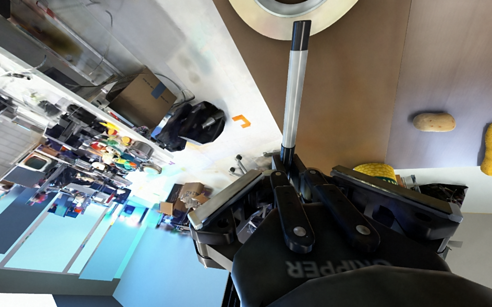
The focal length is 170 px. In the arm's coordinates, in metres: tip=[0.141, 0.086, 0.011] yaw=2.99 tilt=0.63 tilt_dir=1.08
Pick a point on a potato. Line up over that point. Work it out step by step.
Potato: pixel (423, 124)
Going straight down, the gripper lands at: (291, 97)
Error right in the image ~ 0.263 m
Error up in the image ~ -0.113 m
Image right, in the arm's axes = (cos(yaw), sin(yaw)) = (cos(2.99), sin(2.99)) = (-0.989, 0.151)
Image up, in the arm's axes = (-sin(yaw), cos(yaw)) = (-0.151, -0.989)
Move = error right * image right + error up * image up = 0.263 * (-0.989, 0.151) + (-0.113) * (-0.151, -0.989) = (-0.243, 0.151) m
Goal = tip + move = (0.141, 0.086) + (-0.243, 0.151) = (-0.102, 0.237) m
Length of the move = sqrt((-0.243)**2 + 0.151**2) = 0.286 m
Lined up already (within 0.02 m)? 0.286 >= 0.02, so no
